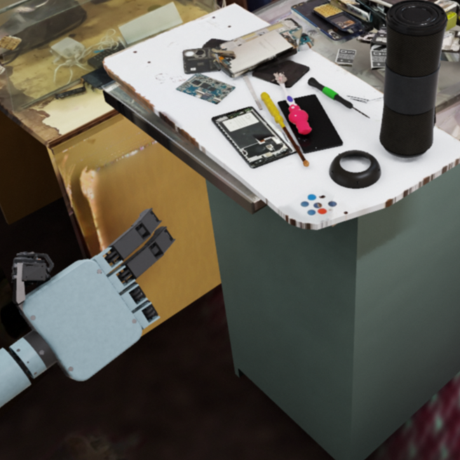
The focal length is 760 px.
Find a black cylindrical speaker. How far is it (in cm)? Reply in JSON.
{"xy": [400, 132], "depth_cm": 118.3}
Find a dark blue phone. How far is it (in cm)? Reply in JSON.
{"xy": [305, 15], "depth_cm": 156.8}
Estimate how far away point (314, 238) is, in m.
1.497
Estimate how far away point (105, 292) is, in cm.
82.5
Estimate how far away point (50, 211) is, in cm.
277.8
